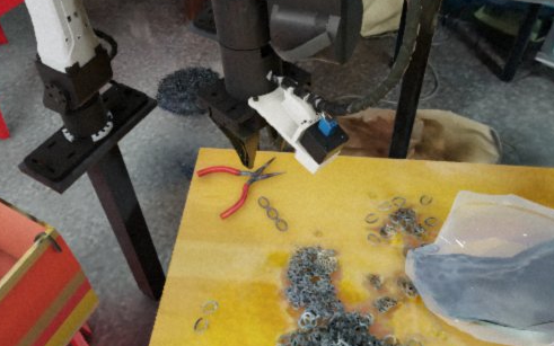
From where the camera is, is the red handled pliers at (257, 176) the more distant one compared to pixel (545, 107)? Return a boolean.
false
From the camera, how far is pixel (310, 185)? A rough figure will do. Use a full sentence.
From the viewpoint of this photo, pixel (310, 185) is 0.7 m away.
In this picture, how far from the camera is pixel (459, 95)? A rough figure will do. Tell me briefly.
Judging by eye, pixel (459, 95) is 1.6 m from the camera.
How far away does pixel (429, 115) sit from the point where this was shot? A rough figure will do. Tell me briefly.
Pixel (429, 115) lies at roughly 1.3 m from the camera.
